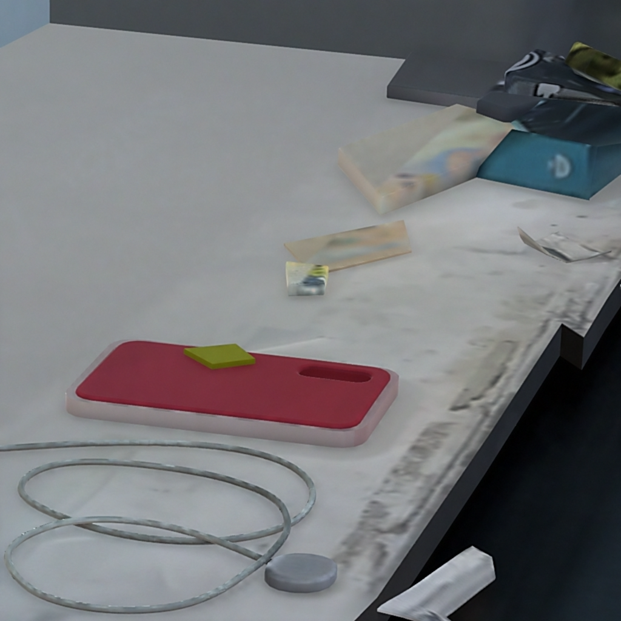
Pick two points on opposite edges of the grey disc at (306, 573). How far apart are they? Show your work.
Real size: about 2.9 cm
Opposite edges: (264, 573), (337, 573)
Size in pixels = 337 - 264 = 73 px
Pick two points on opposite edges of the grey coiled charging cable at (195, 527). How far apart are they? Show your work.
Real size: about 10.3 cm
Opposite edges: (38, 527), (291, 527)
Size in pixels = 291 - 38 = 253 px
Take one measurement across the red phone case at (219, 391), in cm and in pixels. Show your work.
Real size: about 14.5 cm
Opposite edges: (80, 375), (387, 411)
Size in pixels = sqrt((387 - 80)^2 + (411 - 375)^2) = 309 px
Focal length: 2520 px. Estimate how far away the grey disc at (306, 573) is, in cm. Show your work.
Distance = focal length * real size / size in pixels = 2520 * 2.9 / 73 = 100.1 cm
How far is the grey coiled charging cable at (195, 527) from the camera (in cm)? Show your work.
Distance = focal length * real size / size in pixels = 2520 * 10.3 / 253 = 102.6 cm
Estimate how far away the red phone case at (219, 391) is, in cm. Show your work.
Distance = focal length * real size / size in pixels = 2520 * 14.5 / 309 = 118.3 cm
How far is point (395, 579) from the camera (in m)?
1.013
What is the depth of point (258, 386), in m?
1.174
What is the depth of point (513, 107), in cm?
163.4
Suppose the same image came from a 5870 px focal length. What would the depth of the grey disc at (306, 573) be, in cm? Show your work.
Distance = focal length * real size / size in pixels = 5870 * 2.9 / 73 = 233.2 cm
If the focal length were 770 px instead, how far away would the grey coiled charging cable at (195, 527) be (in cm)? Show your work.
Distance = focal length * real size / size in pixels = 770 * 10.3 / 253 = 31.3 cm
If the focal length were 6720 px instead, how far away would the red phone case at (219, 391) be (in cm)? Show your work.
Distance = focal length * real size / size in pixels = 6720 * 14.5 / 309 = 315.3 cm
